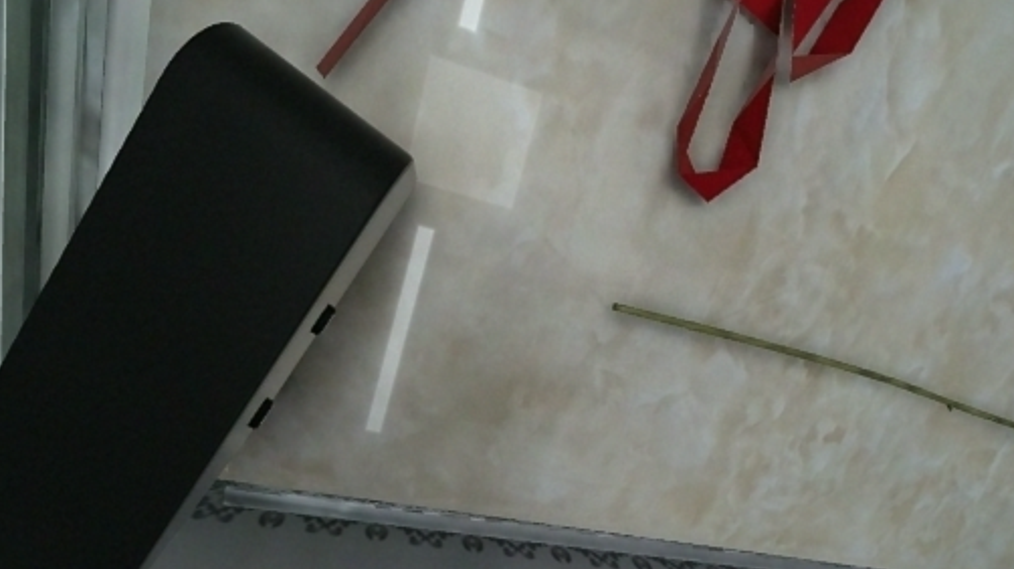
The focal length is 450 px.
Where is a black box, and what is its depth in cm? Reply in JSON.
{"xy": [162, 354], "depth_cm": 8.8}
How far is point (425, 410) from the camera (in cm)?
21.6
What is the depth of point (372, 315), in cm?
20.1
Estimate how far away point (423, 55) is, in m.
0.176
